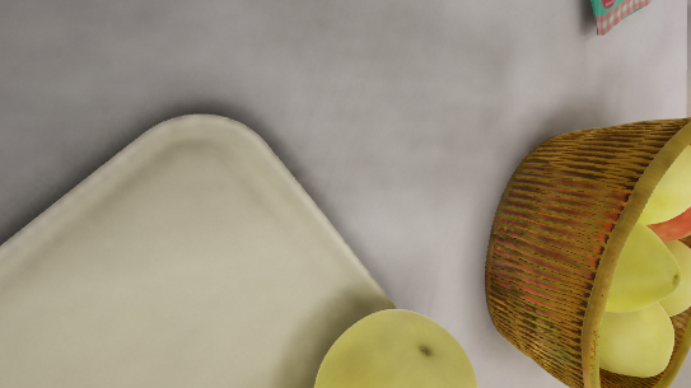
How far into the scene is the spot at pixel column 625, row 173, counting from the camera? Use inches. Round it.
Roughly 8 in.
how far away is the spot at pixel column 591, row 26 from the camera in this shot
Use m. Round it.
Roughly 0.30 m.
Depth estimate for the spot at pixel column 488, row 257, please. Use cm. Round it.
27 cm, roughly.
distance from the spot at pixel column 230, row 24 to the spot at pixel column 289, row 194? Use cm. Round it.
It comes to 7 cm.
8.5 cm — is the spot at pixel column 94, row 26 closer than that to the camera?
No
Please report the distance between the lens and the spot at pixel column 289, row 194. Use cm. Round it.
Looks like 16 cm.
